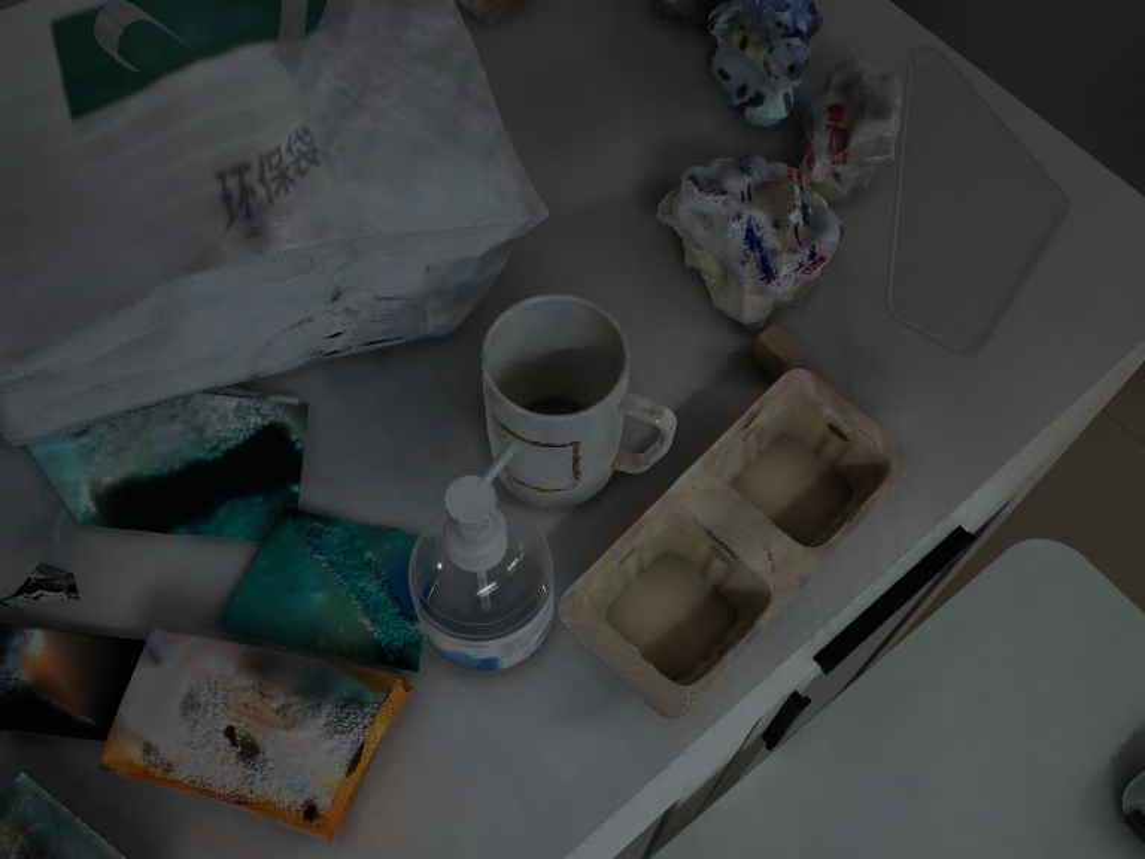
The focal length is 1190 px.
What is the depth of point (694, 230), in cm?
76.6
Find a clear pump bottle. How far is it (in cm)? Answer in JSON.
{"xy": [503, 609], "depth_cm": 60.3}
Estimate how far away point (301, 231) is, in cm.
59.2
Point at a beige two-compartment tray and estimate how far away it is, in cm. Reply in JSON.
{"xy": [699, 594], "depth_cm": 69.5}
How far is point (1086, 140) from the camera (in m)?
1.861
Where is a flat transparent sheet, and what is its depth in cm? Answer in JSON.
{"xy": [965, 193], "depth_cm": 83.2}
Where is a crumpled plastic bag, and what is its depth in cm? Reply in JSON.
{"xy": [837, 133], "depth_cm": 80.6}
